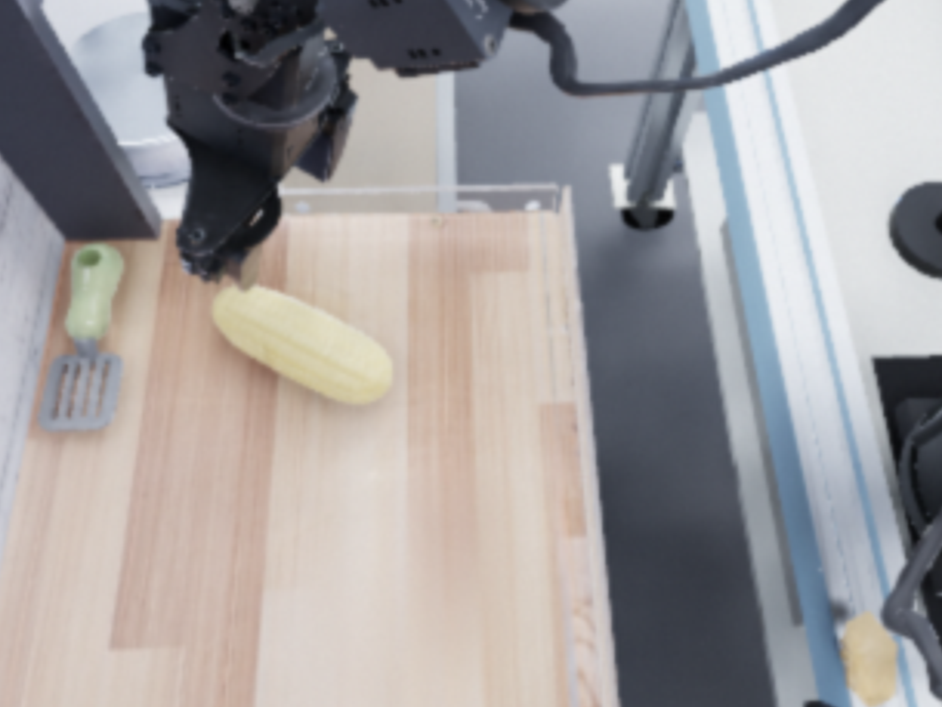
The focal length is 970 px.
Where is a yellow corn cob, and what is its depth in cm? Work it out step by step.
Pixel: (365, 365)
Endpoints: (216, 299), (388, 385)
Span in pixels = √((388 - 216)² + (385 - 299)²) = 192 px
Physical span ≈ 9.0 cm
Distance from the camera = focal length × physical span / span in pixels = 970 × 9.0 / 192 = 45.5 cm
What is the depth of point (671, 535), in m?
0.956
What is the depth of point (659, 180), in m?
0.999
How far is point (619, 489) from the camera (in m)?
0.974
